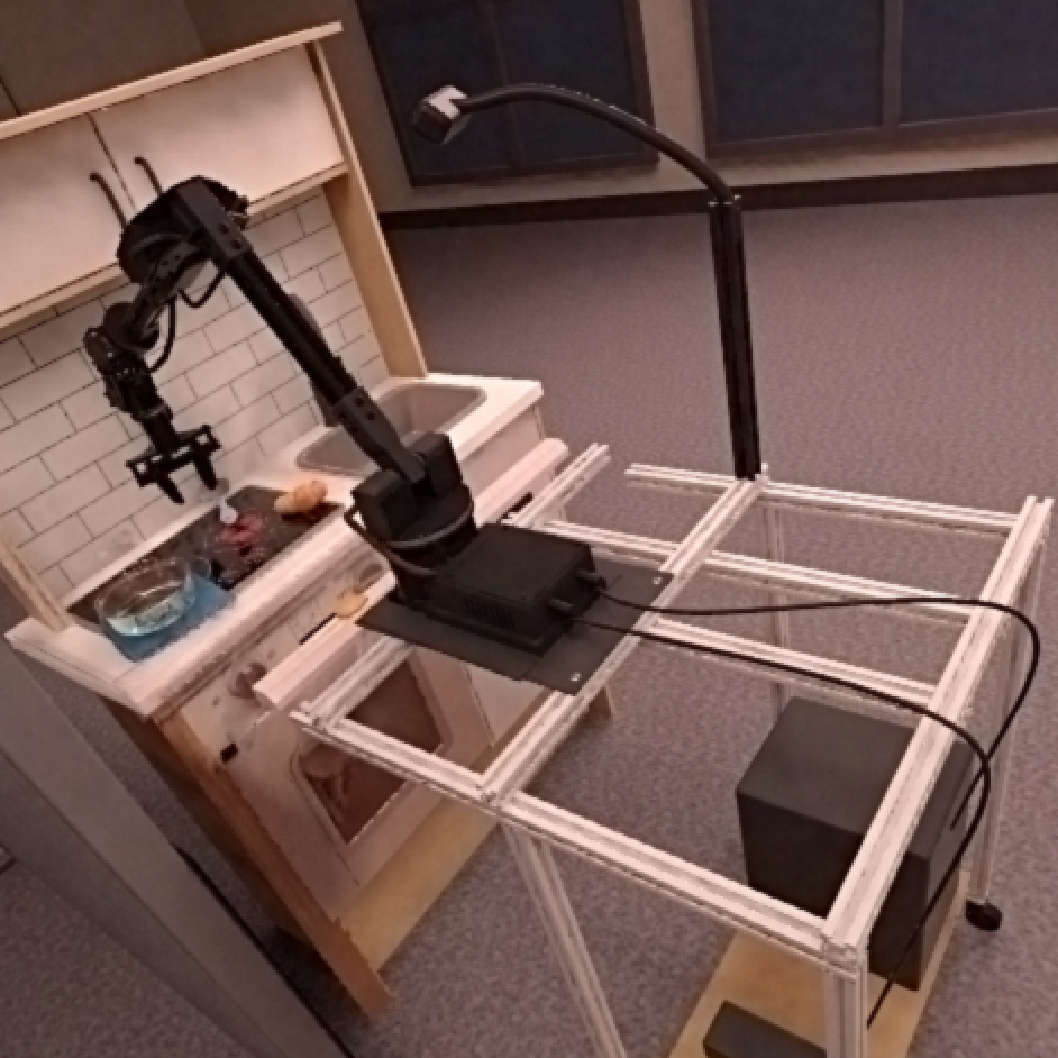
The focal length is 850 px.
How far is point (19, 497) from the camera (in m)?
0.93
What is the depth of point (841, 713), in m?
0.97
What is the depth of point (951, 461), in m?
1.93
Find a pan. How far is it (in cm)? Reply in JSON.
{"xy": [133, 607], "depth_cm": 90.2}
